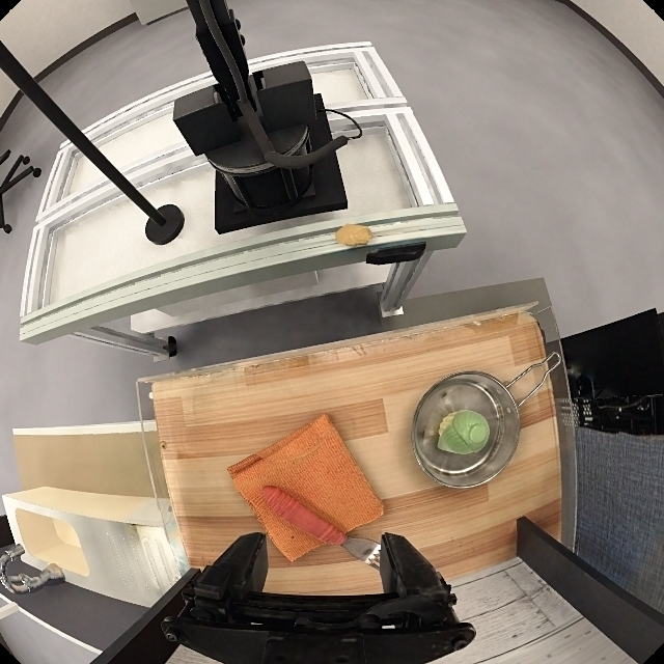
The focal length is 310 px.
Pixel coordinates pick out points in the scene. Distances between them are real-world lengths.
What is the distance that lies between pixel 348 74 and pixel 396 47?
1.148m

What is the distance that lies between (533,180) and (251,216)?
3.473 ft

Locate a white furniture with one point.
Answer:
(112,429)

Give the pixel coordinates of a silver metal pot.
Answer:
(454,473)

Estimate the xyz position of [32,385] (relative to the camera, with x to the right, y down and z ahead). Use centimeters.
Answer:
(-117.4, 21.0, 81.8)

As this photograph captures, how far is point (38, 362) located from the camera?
834mm

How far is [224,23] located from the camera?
0.367 ft

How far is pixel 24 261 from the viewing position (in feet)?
3.068

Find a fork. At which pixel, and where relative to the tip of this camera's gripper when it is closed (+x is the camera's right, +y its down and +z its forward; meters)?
(315, 522), offset (-0.008, 0.052, 0.100)

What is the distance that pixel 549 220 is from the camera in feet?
2.710

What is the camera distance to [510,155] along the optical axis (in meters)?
0.881

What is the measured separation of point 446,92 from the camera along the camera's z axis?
3.130 feet

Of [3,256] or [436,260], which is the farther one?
[3,256]

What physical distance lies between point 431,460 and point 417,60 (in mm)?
1569

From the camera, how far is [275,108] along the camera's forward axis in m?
0.196

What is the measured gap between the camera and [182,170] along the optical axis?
36.6 centimetres

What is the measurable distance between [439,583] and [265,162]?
0.273 m

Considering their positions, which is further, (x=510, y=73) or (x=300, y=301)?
(x=510, y=73)

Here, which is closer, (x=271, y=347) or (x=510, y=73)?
(x=271, y=347)

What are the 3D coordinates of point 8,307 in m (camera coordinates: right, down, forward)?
(-1.502, -0.113, 0.898)
